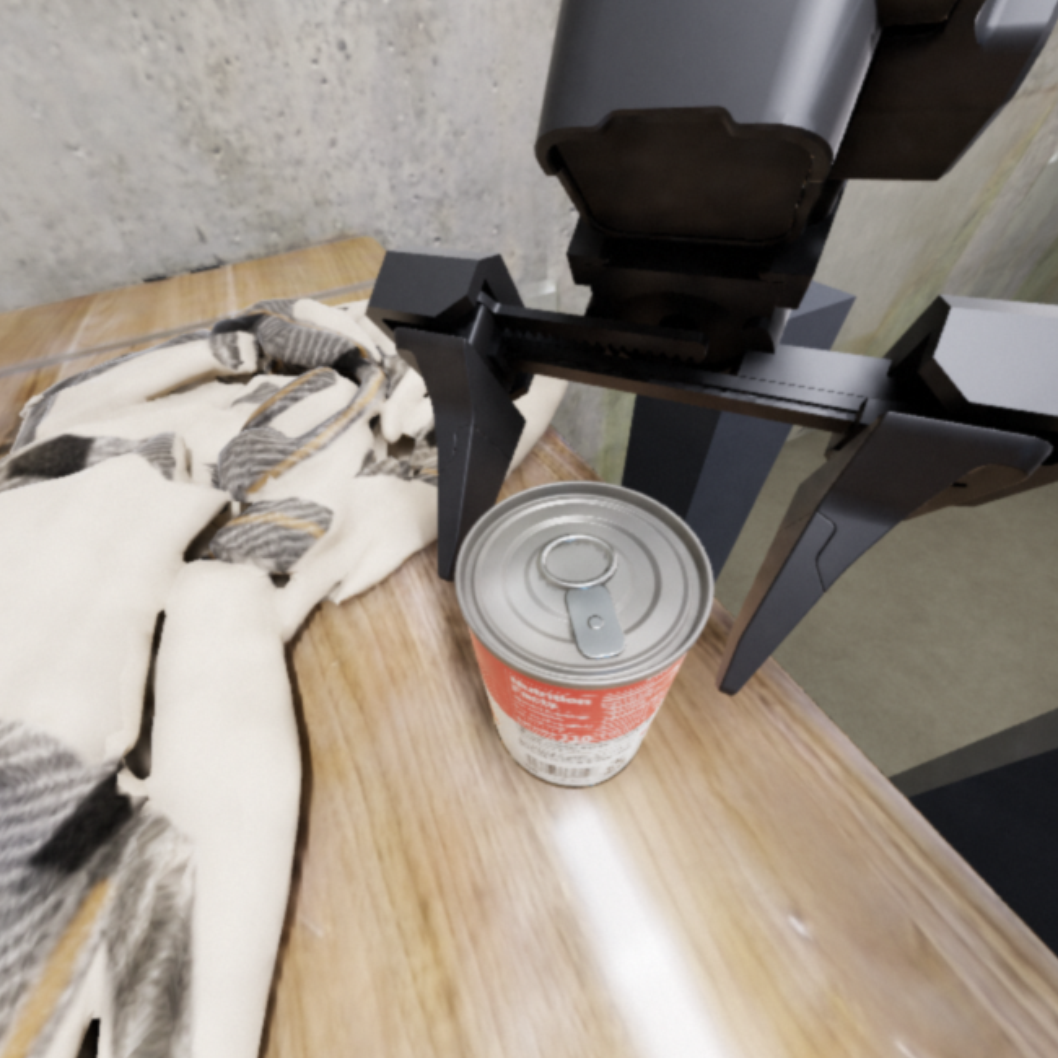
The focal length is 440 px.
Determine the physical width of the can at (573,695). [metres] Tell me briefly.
Probably around 0.062m.

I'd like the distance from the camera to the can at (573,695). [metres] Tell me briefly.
Roughly 0.101m.

